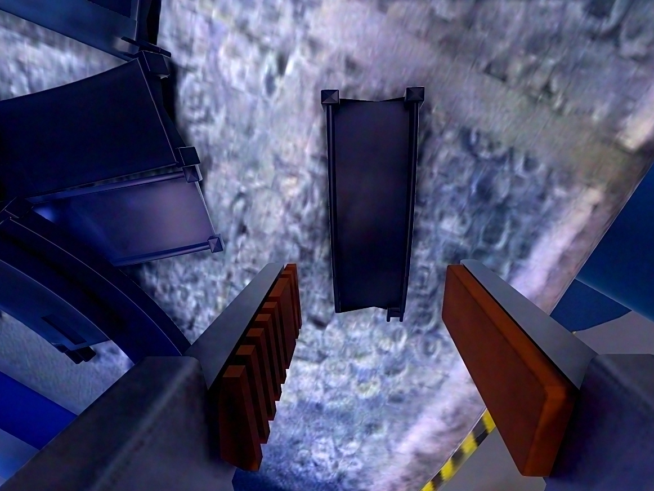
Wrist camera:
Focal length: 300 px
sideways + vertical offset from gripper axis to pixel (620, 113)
right by 5.4 centimetres, then up by 3.9 centimetres
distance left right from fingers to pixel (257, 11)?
left by 2.4 centimetres
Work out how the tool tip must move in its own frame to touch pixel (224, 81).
left by 3.3 centimetres, then up by 4.5 centimetres, then forward by 1.3 centimetres
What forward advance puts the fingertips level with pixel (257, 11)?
1.3 centimetres
